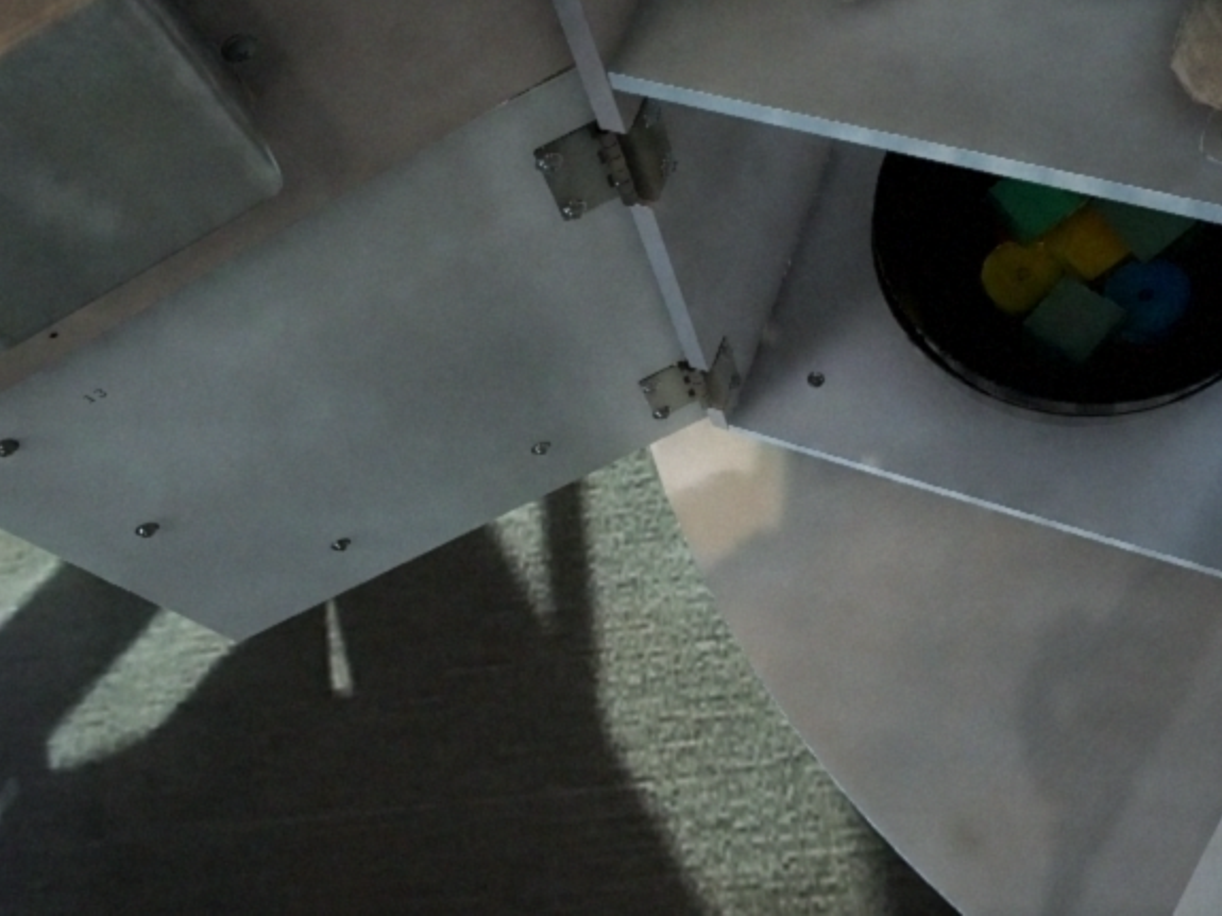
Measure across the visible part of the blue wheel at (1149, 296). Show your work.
Real span: about 3.7 cm
Endpoints: (1133, 261), (1170, 339)
Span in pixels = sqrt((1170 - 1133)^2 + (339 - 261)^2) = 86 px
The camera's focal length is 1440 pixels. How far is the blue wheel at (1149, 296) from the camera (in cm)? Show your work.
Distance from the camera = focal length * real span / span in pixels = 1440 * 3.7 / 86 = 62.0 cm
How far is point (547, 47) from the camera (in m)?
0.40
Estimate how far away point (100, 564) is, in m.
0.56
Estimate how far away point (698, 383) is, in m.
0.62
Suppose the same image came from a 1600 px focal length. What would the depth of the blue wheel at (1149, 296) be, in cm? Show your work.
Distance from the camera = focal length * real span / span in pixels = 1600 * 3.7 / 86 = 68.8 cm
